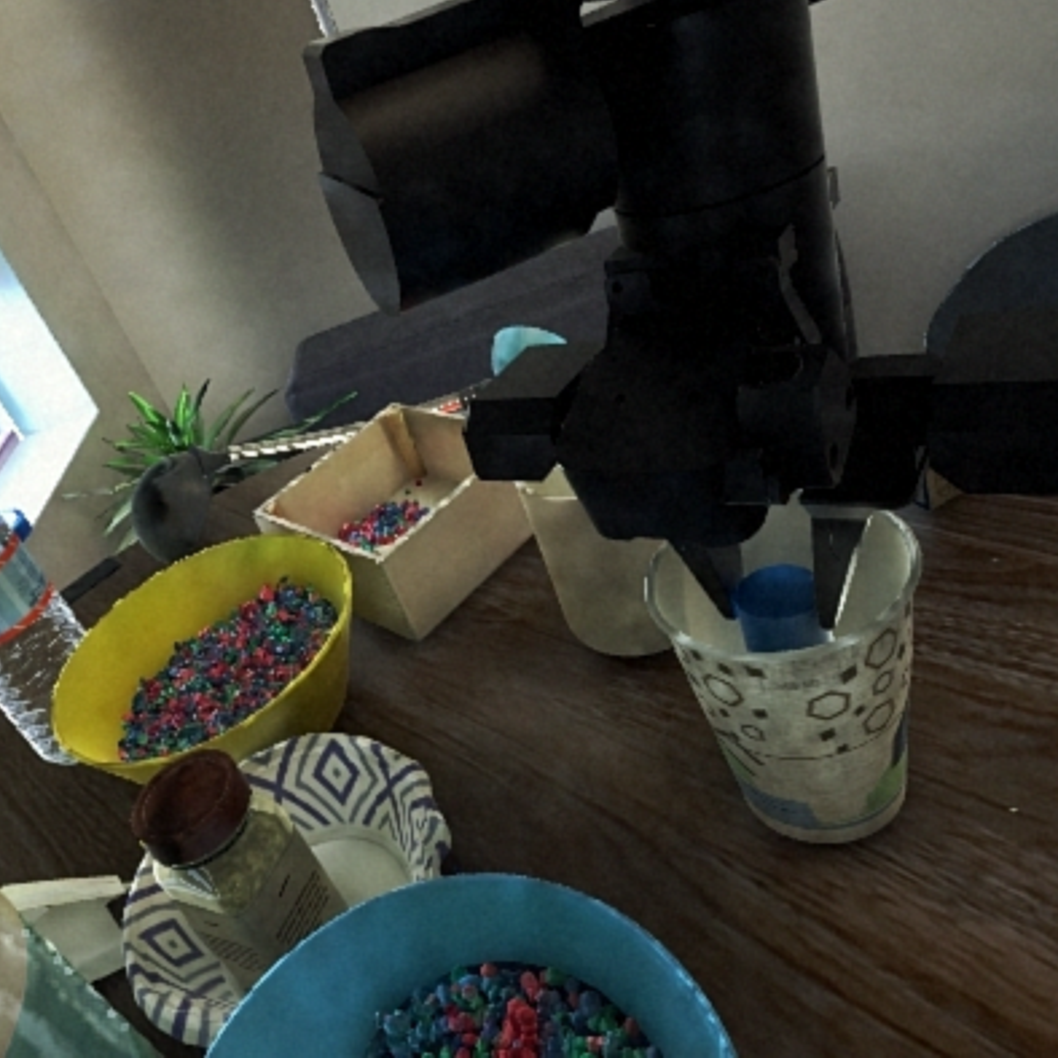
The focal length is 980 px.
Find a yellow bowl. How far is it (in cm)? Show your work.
Position in the image: (261, 643)
Endpoints: (51, 718), (351, 609)
Apparent size = sqrt((351 - 51)**2 + (718 - 609)**2) = 319 px
True size ~ 17.2 cm
Depth = focal length * true size / apparent size = 980 * 17.2 / 319 = 52.8 cm
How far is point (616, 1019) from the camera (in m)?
0.313
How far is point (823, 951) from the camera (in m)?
0.341
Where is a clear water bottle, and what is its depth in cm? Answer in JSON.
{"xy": [1, 637], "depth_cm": 53.1}
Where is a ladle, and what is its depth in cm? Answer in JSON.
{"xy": [175, 530], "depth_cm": 70.1}
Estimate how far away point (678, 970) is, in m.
0.285
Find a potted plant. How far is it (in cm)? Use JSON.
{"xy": [157, 444], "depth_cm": 158.4}
